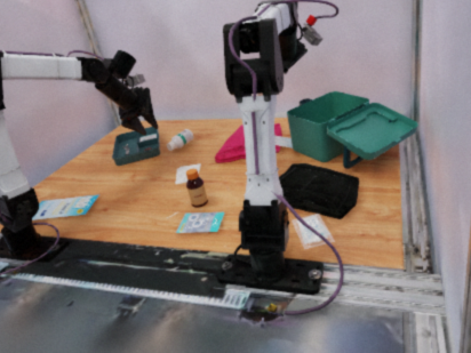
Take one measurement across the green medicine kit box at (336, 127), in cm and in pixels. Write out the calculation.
Physical size ≈ 32.0 cm
Edge pixels: (286, 114), (396, 144)
Size in pixels = √((396 - 286)² + (144 - 114)²) = 114 px
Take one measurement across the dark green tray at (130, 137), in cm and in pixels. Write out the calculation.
Physical size ≈ 15.6 cm
Edge pixels: (113, 151), (158, 140)
Size in pixels = √((158 - 113)² + (151 - 140)²) = 46 px
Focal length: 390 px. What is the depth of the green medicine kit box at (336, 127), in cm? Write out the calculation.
Distance = focal length · physical size / size in pixels = 390 · 32.0 / 114 = 109.5 cm
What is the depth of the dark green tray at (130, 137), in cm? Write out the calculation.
Distance = focal length · physical size / size in pixels = 390 · 15.6 / 46 = 132.3 cm
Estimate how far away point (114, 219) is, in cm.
99.6
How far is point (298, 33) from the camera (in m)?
1.322
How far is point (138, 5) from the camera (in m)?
1.439
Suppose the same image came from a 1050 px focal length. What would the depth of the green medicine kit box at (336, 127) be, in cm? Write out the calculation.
Distance = focal length · physical size / size in pixels = 1050 · 32.0 / 114 = 294.7 cm
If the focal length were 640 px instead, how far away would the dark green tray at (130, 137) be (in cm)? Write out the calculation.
Distance = focal length · physical size / size in pixels = 640 · 15.6 / 46 = 217.0 cm
